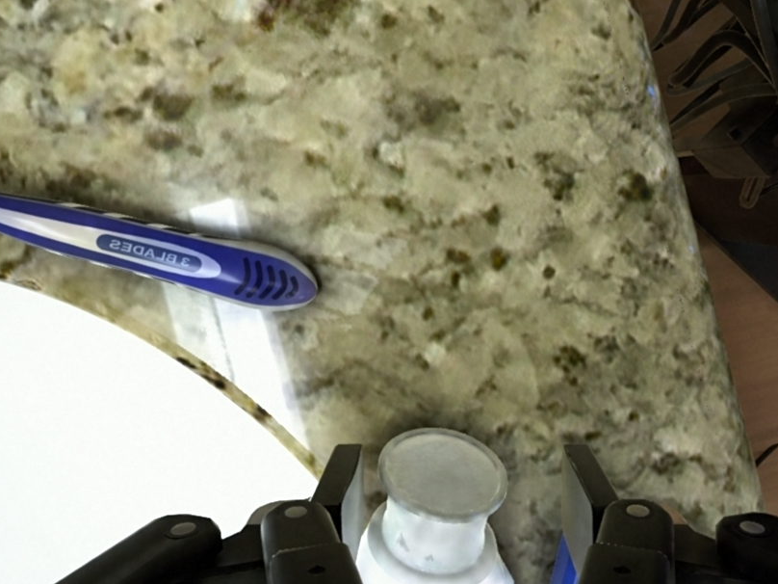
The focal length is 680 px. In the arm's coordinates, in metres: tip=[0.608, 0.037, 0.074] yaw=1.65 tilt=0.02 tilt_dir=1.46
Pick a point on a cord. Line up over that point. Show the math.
Cord: at (766, 39)
Spot straight below the gripper: (461, 469)
Gap right in the picture ~ 0.143 m
Gap up in the picture ~ 0.141 m
Picture right, in the arm's axes = (cos(yaw), sin(yaw)) = (cos(1.65), sin(1.65)) = (-0.079, 0.997)
Picture up, in the arm's axes = (-sin(yaw), cos(yaw)) = (-0.997, -0.079)
Move = gap right * picture right + gap up * picture up = 0.143 * (-0.079, 0.997) + 0.141 * (-0.997, -0.079) = (-0.152, 0.131) m
New position = tip + move = (0.608, 0.037) + (-0.152, 0.131) = (0.456, 0.168) m
Distance to move = sqrt((-0.152)**2 + 0.131**2) = 0.201 m
Already lined up (within 0.02 m)? 0.201 >= 0.02, so no
